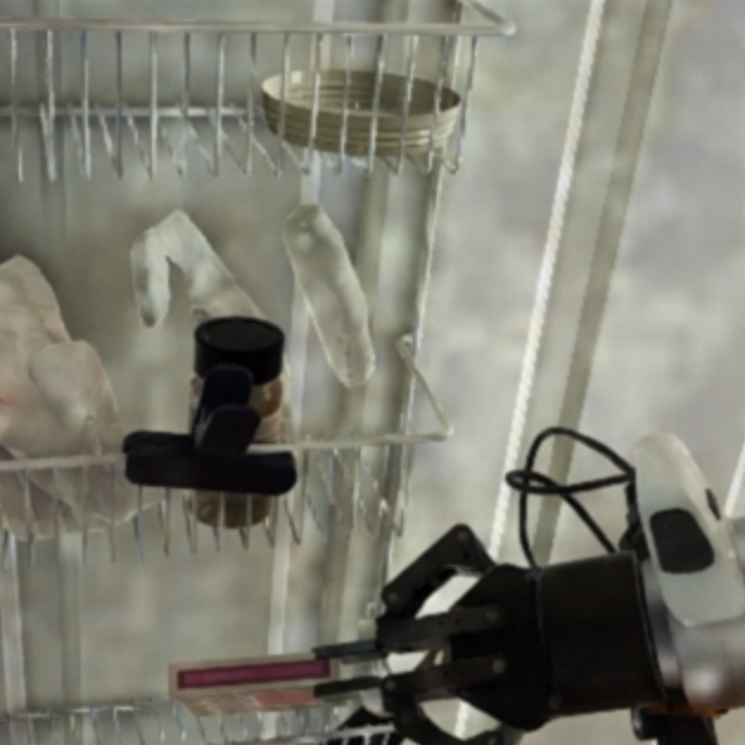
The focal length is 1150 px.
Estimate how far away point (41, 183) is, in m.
0.592
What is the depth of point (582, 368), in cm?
72.2
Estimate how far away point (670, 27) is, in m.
0.619
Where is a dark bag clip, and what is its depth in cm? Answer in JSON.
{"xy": [221, 411], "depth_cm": 50.9}
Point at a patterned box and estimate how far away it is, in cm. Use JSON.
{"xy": [243, 693], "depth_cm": 62.2}
